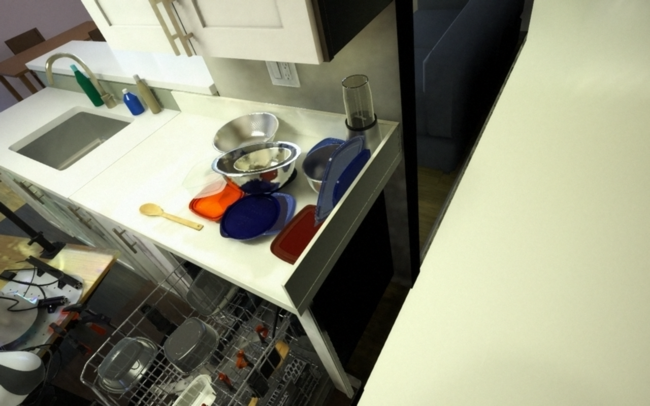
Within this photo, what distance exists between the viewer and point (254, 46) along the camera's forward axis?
2.543ft

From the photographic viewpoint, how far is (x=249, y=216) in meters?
1.089

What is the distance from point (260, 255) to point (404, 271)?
0.969 meters

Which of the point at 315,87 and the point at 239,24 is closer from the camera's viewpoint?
the point at 239,24

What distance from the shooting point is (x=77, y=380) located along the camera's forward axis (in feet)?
6.136

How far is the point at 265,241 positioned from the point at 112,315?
1632 mm

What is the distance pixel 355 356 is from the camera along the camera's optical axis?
166.5 cm

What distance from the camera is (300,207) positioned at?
43.84 inches

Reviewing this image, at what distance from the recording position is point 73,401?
1315 mm

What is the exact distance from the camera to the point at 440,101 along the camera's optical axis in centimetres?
196.7

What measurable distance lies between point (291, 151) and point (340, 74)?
0.293 meters

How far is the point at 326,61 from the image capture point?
724mm

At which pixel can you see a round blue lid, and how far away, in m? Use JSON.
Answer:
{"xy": [245, 228], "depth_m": 1.057}

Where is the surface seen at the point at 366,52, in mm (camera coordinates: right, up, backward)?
(121, 436, -1024)

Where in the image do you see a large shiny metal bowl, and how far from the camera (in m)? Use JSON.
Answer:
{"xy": [251, 179], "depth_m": 1.041}

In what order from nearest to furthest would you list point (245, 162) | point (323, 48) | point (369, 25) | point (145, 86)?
1. point (323, 48)
2. point (369, 25)
3. point (245, 162)
4. point (145, 86)

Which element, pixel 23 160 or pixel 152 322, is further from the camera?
pixel 23 160

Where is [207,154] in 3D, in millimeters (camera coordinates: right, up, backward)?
(-477, 199, -1441)

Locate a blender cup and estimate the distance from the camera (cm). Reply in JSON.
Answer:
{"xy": [363, 113], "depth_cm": 102.3}

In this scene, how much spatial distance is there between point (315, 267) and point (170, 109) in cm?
134.5

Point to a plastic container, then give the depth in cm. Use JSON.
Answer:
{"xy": [205, 338], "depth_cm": 117.5}
